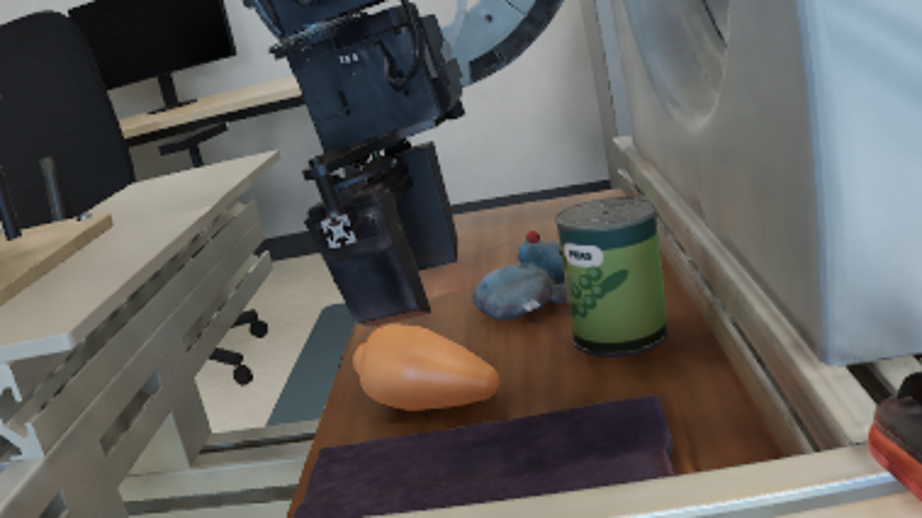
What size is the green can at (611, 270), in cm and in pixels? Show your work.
Real size ≈ 6.8 cm
Opposite edges: (604, 199), (620, 357)
Size in the image = √((620 - 604)² + (357 - 199)²) = 159 px
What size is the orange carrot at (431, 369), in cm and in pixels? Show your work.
Real size ≈ 5.8 cm
Opposite edges: (352, 361), (498, 377)
Size in the image = √((498 - 352)² + (377 - 361)²) = 147 px
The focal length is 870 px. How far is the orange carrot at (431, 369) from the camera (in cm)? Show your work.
Depth = focal length × real size / size in the image = 870 × 5.8 / 147 = 34.3 cm
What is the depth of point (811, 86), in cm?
19.3
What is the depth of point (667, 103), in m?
0.399
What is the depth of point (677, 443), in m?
0.278
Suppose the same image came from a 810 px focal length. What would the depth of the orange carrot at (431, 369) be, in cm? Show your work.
Depth = focal length × real size / size in the image = 810 × 5.8 / 147 = 32.0 cm
